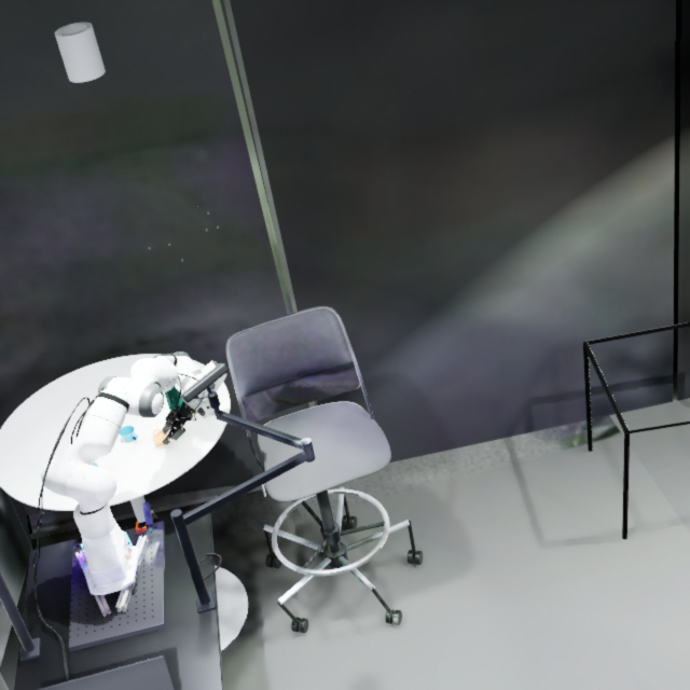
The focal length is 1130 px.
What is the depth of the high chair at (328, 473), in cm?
430.8
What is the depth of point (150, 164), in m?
4.524
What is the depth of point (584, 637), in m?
4.450
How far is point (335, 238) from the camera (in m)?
4.773
